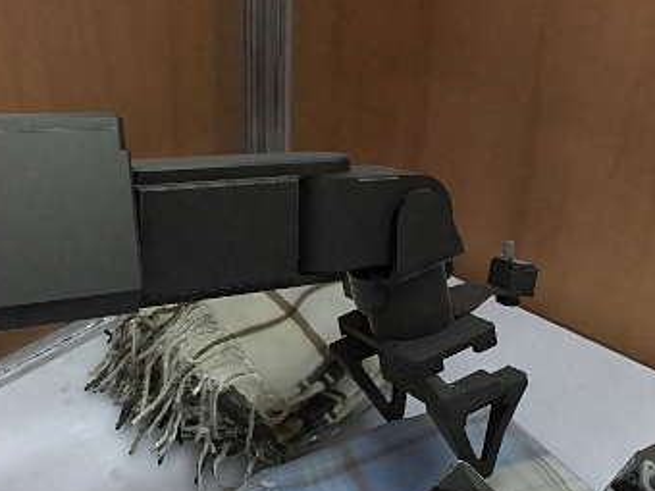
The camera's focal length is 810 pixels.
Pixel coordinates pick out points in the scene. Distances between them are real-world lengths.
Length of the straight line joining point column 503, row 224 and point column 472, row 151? Point column 472, row 151 lies at a distance from point column 503, row 224 of about 7.7 cm.
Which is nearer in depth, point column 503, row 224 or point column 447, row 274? Between point column 503, row 224 and point column 447, row 274, the lens is nearest to point column 447, row 274.
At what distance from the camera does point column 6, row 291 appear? Point column 6, row 291 has a depth from the camera of 36.8 cm.
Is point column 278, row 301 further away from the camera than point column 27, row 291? yes
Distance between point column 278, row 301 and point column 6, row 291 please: The straight-line distance between point column 278, row 301 and point column 6, row 291 is 37.6 cm.
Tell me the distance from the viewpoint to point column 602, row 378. The distance between the lens and point column 602, row 378 is 74.0 cm.
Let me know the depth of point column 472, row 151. From the viewpoint of this photo, point column 472, row 151 is 79.1 cm away.
